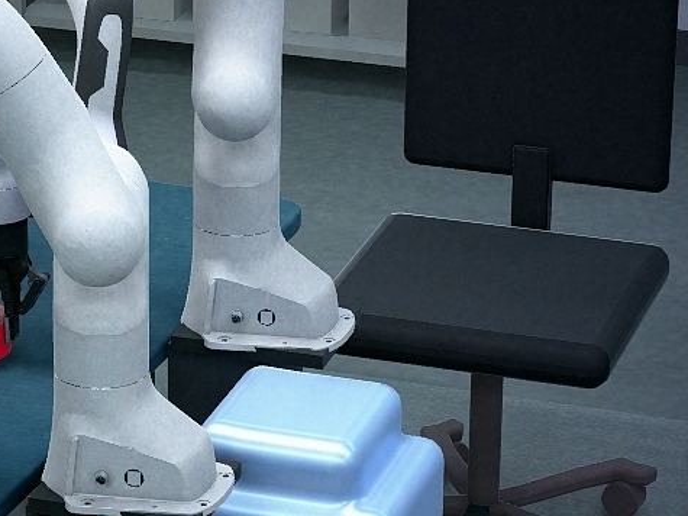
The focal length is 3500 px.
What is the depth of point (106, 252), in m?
3.846
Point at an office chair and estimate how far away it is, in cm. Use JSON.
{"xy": [526, 286], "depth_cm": 541.2}
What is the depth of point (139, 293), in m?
3.998
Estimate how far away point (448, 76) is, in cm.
562.2
